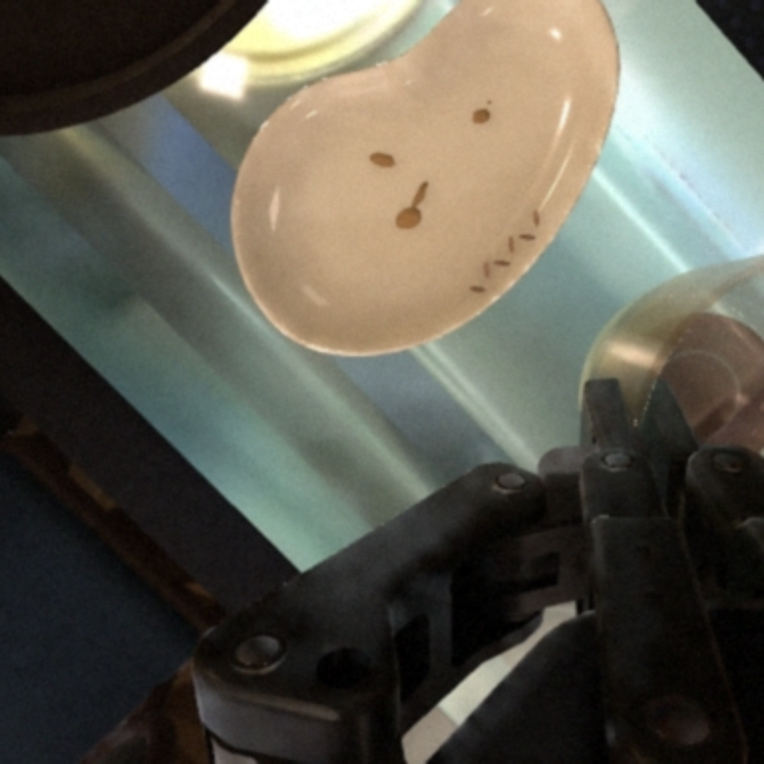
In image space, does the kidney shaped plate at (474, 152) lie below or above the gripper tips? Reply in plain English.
In the frame, the kidney shaped plate at (474, 152) is above the gripper tips.

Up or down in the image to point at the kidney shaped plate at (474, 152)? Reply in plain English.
Camera frame says up.

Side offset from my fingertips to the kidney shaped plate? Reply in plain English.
Roughly 3.4 centimeters to the left for the kidney shaped plate.

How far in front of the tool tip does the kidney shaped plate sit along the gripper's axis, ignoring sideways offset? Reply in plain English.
Looks like 20.4 centimeters.

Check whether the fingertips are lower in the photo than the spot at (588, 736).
No.

